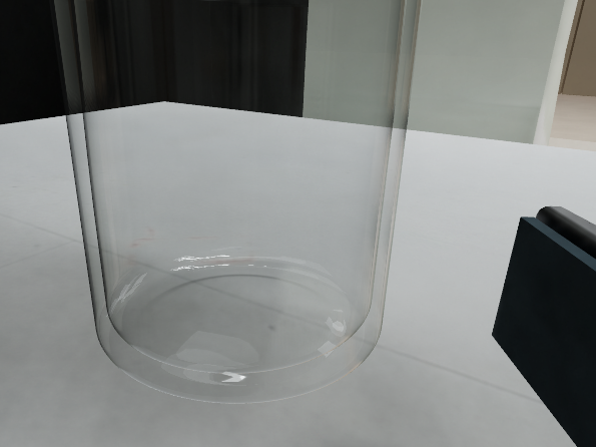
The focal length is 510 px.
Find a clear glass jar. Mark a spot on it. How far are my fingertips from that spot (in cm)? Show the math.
Where the fingertips would meet: pixel (244, 274), depth ≈ 7.8 cm
Clear glass jar: pixel (223, 150), depth ≈ 8.4 cm
Ahead = object depth - fingertip depth = 8.4 - 7.8 = 0.6 cm
Right of the fingertips ≈ -0.4 cm
Down from the fingertips ≈ -2.0 cm
Straight-line distance = √(ahead² + right² + down²) = √(0.6² + (-0.4)² + (-2.0)²) = 2.1 cm
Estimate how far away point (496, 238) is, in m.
0.199
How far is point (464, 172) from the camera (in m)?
0.289
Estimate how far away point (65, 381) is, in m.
0.116
